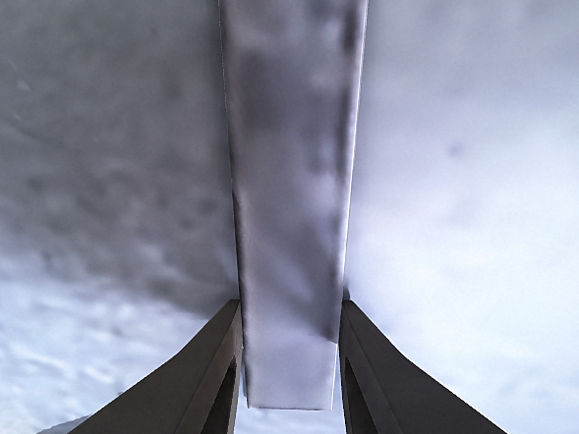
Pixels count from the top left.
Give the depth of the grey ruler at 287,202 relative to the camera.
Approximately 9.6 centimetres
Give the depth of the spot at pixel 328,145 relative to the camera.
Approximately 8.9 centimetres
Give the depth of the spot at pixel 226,325 relative to the camera.
Approximately 9.3 centimetres
Give the depth of the spot at pixel 353,5 relative to the camera.
Approximately 7.6 centimetres
